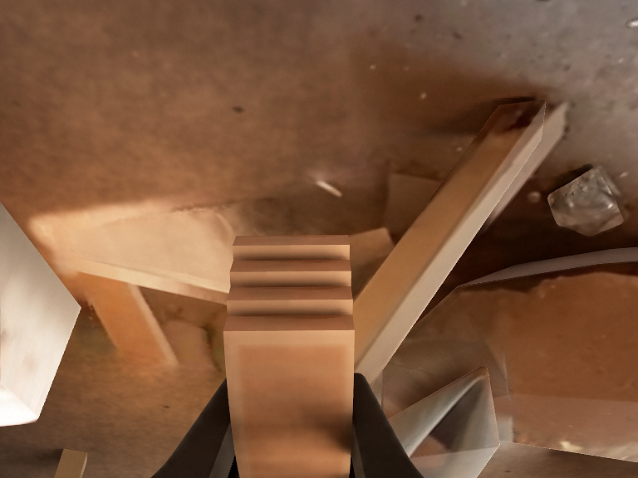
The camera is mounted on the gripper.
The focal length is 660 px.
the surface at 230,336 depth estimate ... 4 inches.
distance camera to the small translucent chunk at 588,206 ... 28 inches.
farther from lens, the surface at 321,418 or the surface at 532,300 ... The surface at 532,300.
closer to viewer the tall wooden stand at 444,244 vs the surface at 345,430 ... The surface at 345,430.
the surface at 385,276 z-depth ... 22 inches.
camera-to-surface at 483,189 distance ... 23 inches.
